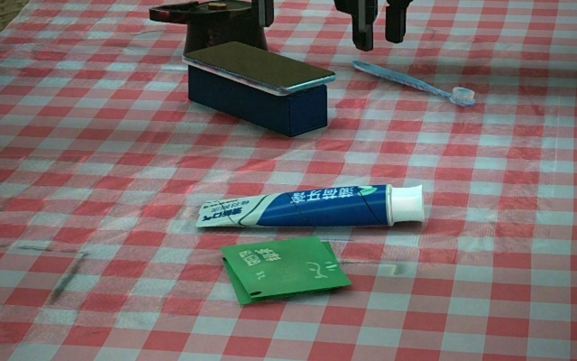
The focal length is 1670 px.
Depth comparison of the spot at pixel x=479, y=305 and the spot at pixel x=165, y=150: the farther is the spot at pixel x=165, y=150.
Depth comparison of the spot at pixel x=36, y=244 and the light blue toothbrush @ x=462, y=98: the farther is the light blue toothbrush @ x=462, y=98.
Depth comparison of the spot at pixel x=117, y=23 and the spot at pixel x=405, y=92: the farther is the spot at pixel x=117, y=23.
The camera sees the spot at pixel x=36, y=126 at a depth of 1.67 m.
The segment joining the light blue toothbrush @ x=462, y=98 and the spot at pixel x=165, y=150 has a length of 0.32 m.
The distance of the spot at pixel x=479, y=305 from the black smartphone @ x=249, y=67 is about 0.48 m.
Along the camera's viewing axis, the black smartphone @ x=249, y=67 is 1.66 m out.
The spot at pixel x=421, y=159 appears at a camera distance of 1.56 m.
